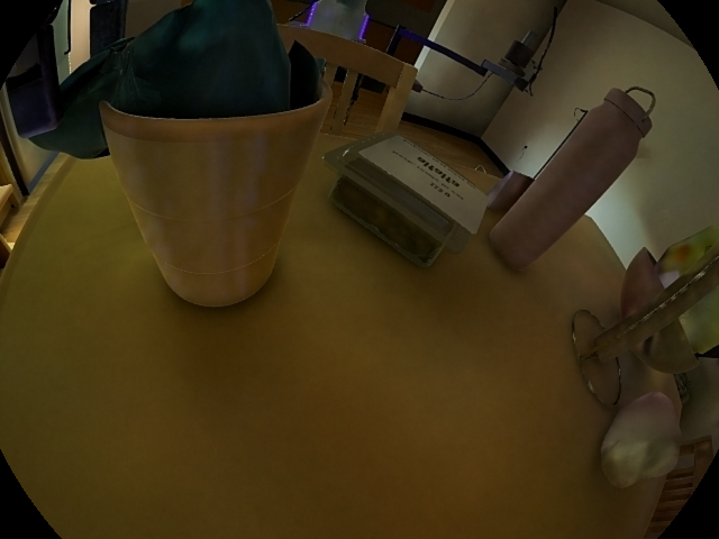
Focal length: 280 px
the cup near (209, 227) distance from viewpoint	10.0 centimeters
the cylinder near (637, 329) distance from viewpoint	21.7 centimeters
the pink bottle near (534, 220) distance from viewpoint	26.1 centimeters
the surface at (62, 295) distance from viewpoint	11.6 centimeters
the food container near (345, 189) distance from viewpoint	24.2 centimeters
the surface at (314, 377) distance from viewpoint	16.2 centimeters
